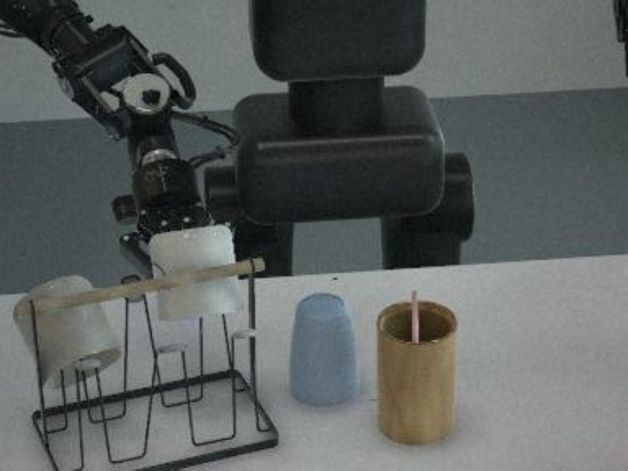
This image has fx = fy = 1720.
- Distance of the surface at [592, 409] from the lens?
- 1.85 metres.
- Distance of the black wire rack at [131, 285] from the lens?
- 1.73 metres.
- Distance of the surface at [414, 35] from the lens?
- 2.11 metres.
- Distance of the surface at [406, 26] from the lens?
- 2.09 metres.
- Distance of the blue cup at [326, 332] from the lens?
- 1.82 metres.
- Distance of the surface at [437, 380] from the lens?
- 1.76 metres.
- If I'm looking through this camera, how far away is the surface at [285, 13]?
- 2.07 metres.
